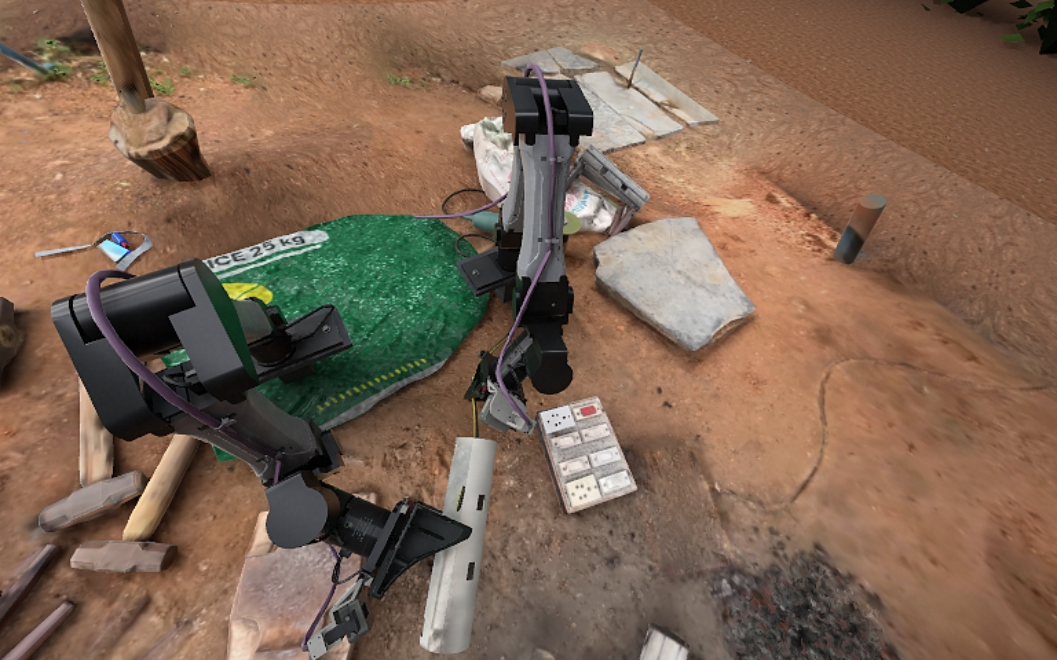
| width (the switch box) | 14.5 cm |
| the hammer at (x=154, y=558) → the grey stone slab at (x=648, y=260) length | 111.6 cm |
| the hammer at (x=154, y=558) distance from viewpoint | 53.6 cm |
